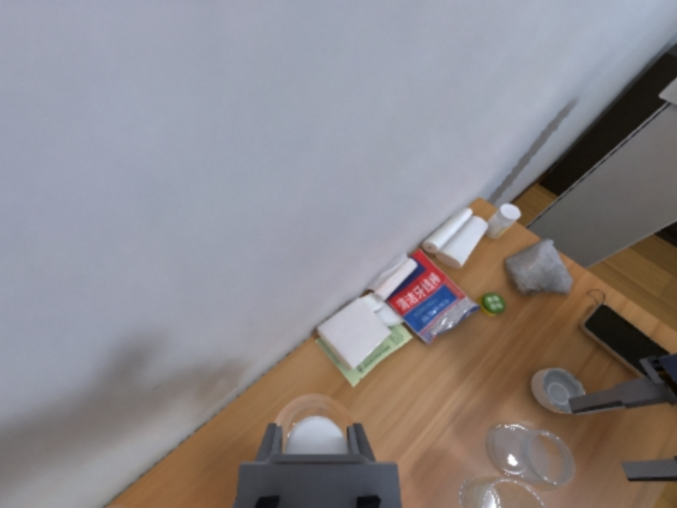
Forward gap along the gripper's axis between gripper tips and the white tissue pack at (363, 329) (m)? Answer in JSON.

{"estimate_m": 0.333}

